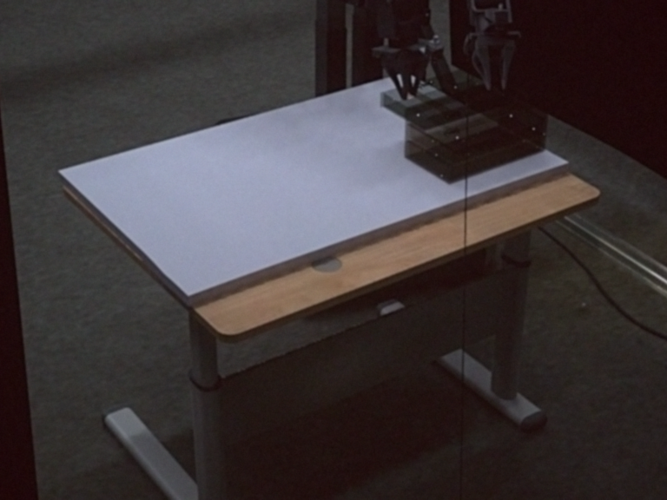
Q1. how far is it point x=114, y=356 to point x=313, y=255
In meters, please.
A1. 0.90

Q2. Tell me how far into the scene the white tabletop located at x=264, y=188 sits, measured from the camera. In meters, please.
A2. 2.32

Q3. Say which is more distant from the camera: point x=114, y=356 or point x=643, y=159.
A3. point x=643, y=159

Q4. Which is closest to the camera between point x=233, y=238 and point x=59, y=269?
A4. point x=233, y=238

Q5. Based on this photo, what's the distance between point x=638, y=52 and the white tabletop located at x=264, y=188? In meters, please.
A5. 1.35

